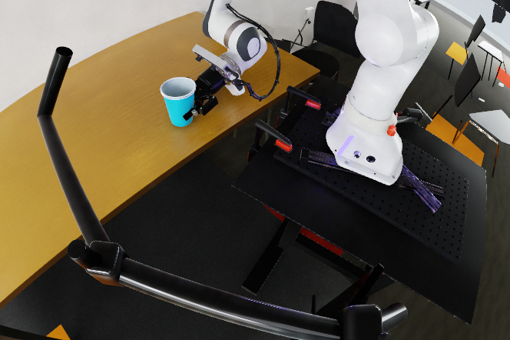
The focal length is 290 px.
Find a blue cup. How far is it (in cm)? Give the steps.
Location: (183, 91)
Edge pixels: (165, 101), (193, 101)
Apparent size = 193 - 165 = 28 px
Actual size ≈ 7.7 cm
Depth = focal length · actual size / apparent size = 290 · 7.7 / 28 = 79.8 cm
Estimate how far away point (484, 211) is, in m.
0.64
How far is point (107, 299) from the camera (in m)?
1.24
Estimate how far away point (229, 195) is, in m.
1.56
